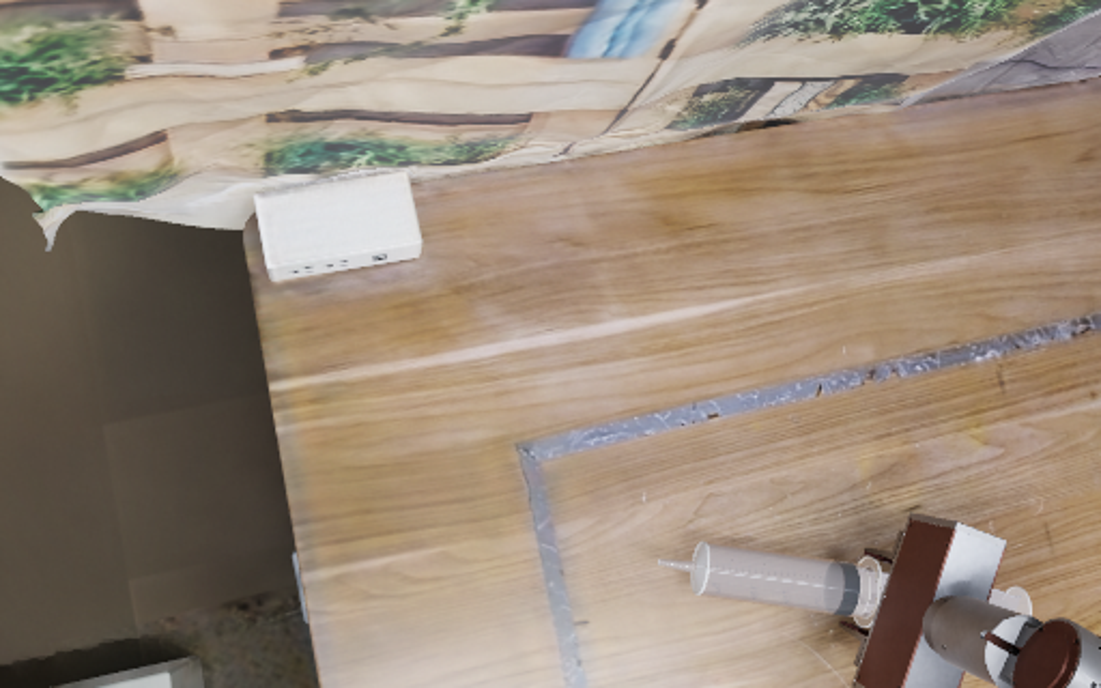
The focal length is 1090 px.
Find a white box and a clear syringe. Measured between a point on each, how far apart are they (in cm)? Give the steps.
White box: at (351, 211), depth ≈ 98.0 cm
Clear syringe: at (740, 562), depth ≈ 95.0 cm
Offset in the image plane ≈ 46.3 cm
Depth offset = 98.0 − 95.0 = 3.0 cm
Total distance = √(offset in the image plane² + depth offset²) = √(46.3² + 3.0²) = 46.4 cm
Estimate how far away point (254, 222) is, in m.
1.010
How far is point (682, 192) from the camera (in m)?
1.091
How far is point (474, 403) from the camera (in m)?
1.011
